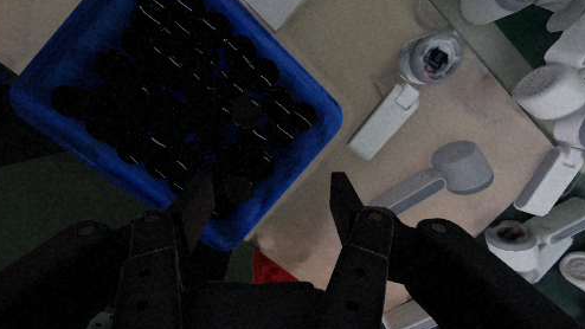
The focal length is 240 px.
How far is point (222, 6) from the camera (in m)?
0.269
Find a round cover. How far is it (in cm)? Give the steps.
Position in the image: (244, 108)
Opposite edges: (231, 113), (262, 113)
Size in the image = 262 - 231 = 31 px
Actual size: about 3.7 cm
Depth = focal length * actual size / size in the image = 240 * 3.7 / 31 = 28.6 cm
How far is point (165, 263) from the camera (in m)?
0.058
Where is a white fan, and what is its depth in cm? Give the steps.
Position in the image: (438, 64)
Opposite edges: (425, 35), (435, 83)
Size in the image = sqrt((435 - 425)^2 + (83 - 35)^2) = 49 px
Actual size: about 5.5 cm
Depth = focal length * actual size / size in the image = 240 * 5.5 / 49 = 26.9 cm
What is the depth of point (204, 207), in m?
0.115
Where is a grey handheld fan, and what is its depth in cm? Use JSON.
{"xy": [452, 160], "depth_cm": 30.4}
